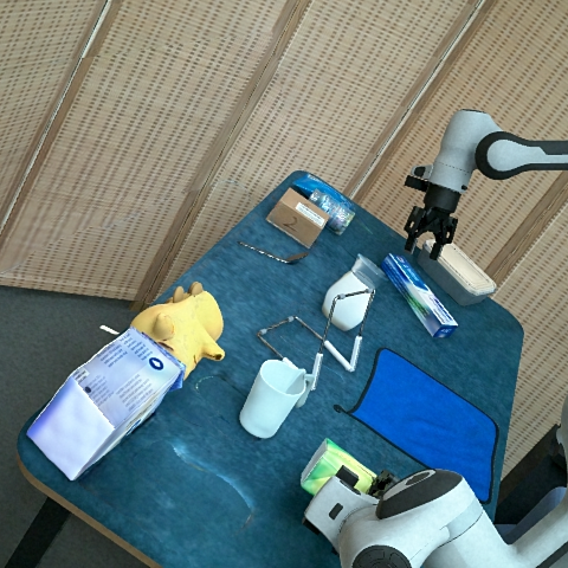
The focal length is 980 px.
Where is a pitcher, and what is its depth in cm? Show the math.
Location: (283, 382)
Edges: (259, 437), (291, 366)
Apparent size = √((291 - 259)² + (437 - 366)²) = 78 px
Real size ≈ 12.4 cm
Distance = focal length × real size / apparent size = 980 × 12.4 / 78 = 155.8 cm
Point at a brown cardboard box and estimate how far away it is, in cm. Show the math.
Location: (294, 214)
Edges: (277, 203), (319, 232)
Apparent size = √((319 - 277)² + (232 - 203)²) = 51 px
Real size ≈ 11.1 cm
Distance = focal length × real size / apparent size = 980 × 11.1 / 51 = 213.3 cm
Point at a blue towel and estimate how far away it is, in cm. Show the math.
Location: (398, 382)
Edges: (367, 382), (494, 462)
Apparent size = √((494 - 367)² + (462 - 382)²) = 150 px
Real size ≈ 29.1 cm
Distance = focal length × real size / apparent size = 980 × 29.1 / 150 = 190.1 cm
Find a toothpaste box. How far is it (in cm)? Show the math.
Location: (430, 307)
Edges: (386, 256), (449, 336)
Apparent size = √((449 - 386)² + (336 - 256)²) = 102 px
Real size ≈ 23.9 cm
Distance = focal length × real size / apparent size = 980 × 23.9 / 102 = 229.6 cm
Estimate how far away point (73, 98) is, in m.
2.36
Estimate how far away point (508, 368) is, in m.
2.22
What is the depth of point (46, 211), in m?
2.57
